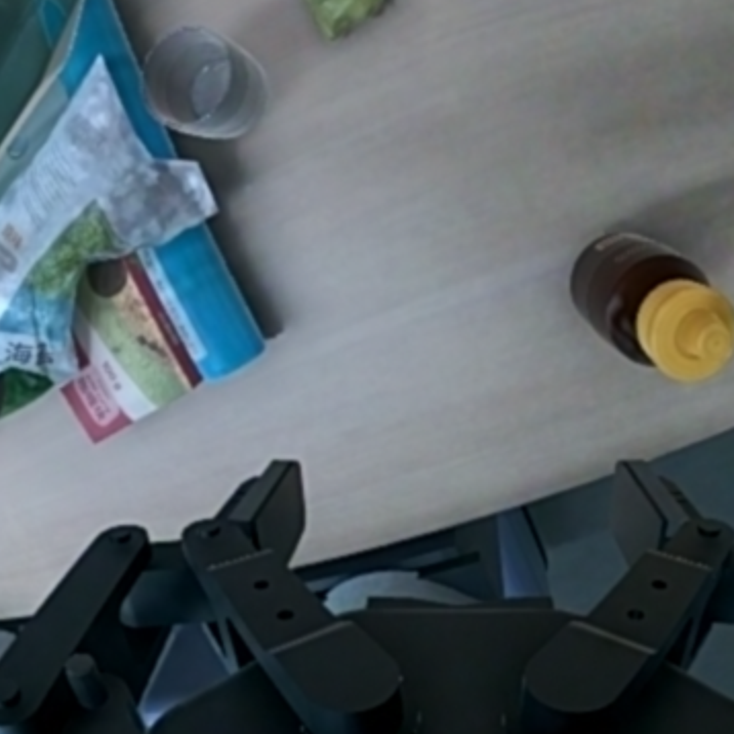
**Question:** Which of these is closer to the viewer: the clear cup at (185,70) or the surface at (240,507)?
**Answer:** The surface at (240,507)

**Question:** Estimate the camera's range to the surface at (304,265). I need it in centimetres. Don't use digits.
**Answer:** Thirty-two centimetres

**Question:** Compute the depth of the surface at (357,419) in camera coordinates. I need it in centimetres. Don't use digits.
**Answer:** Thirty-five centimetres

**Question:** Estimate how far from the lens the surface at (612,167) is. I need it in centimetres. Don't use digits.
**Answer:** Twenty-seven centimetres

**Question:** am i right that the surface at (704,536) is further from camera than the surface at (42,411)
(yes/no)
**Answer:** No

